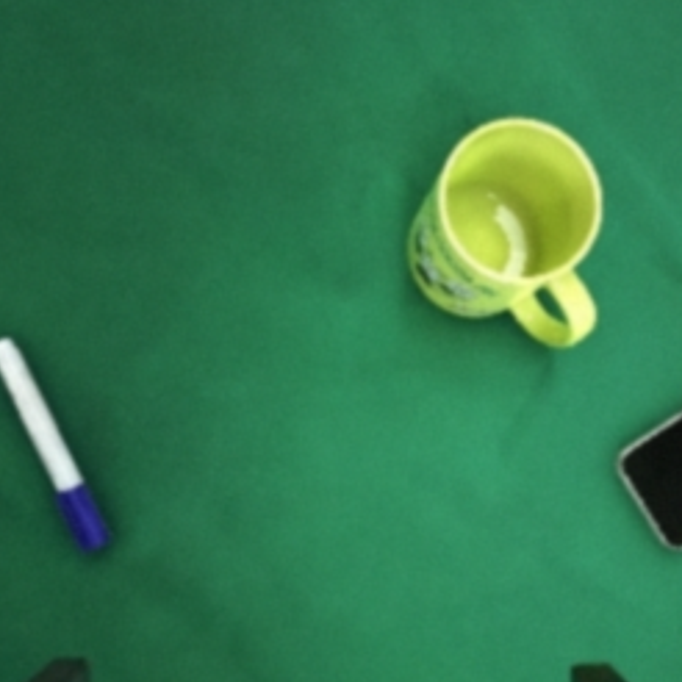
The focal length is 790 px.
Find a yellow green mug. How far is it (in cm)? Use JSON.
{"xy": [533, 217], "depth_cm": 48.9}
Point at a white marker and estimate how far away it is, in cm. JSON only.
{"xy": [9, 375], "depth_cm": 45.1}
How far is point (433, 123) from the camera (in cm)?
49.7
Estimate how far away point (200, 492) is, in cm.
47.1
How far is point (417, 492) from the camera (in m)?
0.49
